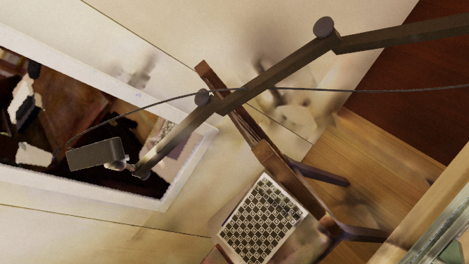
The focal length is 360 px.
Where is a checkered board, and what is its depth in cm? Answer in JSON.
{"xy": [255, 221], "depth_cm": 115.8}
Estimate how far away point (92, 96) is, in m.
0.984
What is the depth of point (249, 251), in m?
1.168
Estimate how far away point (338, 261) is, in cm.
148.9
